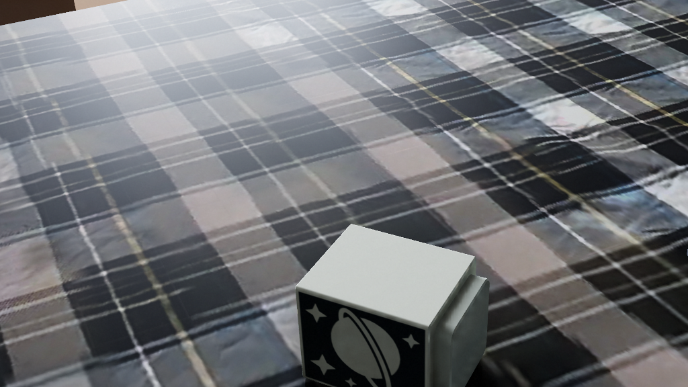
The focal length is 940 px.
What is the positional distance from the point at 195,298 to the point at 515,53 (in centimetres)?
20.5

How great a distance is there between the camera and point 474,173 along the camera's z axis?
1.102ft

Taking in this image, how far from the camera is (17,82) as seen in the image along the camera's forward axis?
1.360 ft

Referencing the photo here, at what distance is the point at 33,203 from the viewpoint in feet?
1.08

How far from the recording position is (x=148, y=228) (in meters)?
0.32

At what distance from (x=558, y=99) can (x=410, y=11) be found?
113 mm

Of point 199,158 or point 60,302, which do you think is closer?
point 60,302

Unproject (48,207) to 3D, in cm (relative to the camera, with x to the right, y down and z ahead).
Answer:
(-10.3, 0.5, 32.9)

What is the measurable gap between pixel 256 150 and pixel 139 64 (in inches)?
3.96

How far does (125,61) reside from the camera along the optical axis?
1.408 feet

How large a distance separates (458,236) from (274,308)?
0.218 feet

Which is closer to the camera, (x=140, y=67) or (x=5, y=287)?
(x=5, y=287)

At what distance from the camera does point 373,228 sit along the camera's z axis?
0.31m

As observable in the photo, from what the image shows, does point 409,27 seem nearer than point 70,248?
No

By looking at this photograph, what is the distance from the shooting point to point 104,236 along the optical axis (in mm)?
312

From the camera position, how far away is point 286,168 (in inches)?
13.55

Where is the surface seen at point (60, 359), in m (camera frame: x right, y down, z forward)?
(-0.079, 0.046, 0.263)

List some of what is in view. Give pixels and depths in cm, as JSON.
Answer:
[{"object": "small white box", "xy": [439, 320], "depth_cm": 22.6}]
